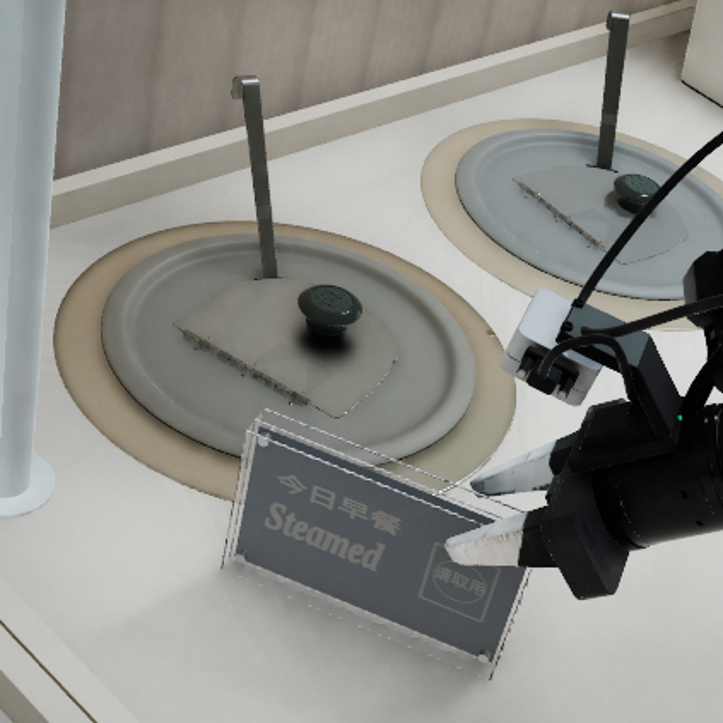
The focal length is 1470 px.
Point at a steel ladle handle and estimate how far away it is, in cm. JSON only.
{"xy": [255, 142], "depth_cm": 100.4}
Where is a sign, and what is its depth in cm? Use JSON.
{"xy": [298, 476], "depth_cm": 75.4}
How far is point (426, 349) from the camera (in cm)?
100.3
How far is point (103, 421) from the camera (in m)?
0.88
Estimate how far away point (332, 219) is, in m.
1.11
